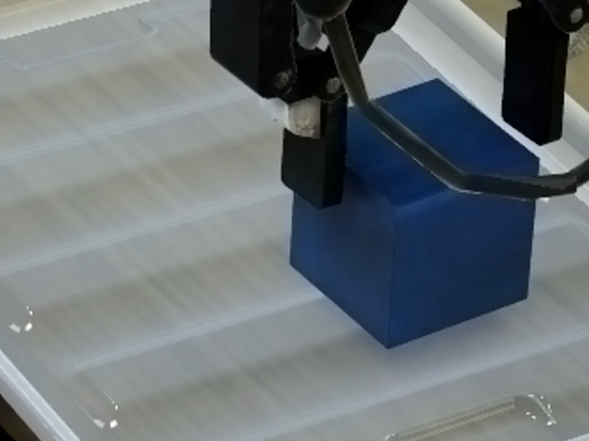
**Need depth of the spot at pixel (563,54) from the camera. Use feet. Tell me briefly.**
That's 4.4ft.

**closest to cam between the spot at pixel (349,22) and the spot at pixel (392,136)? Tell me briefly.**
The spot at pixel (392,136) is nearer.

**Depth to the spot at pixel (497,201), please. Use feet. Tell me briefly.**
4.3ft, roughly.

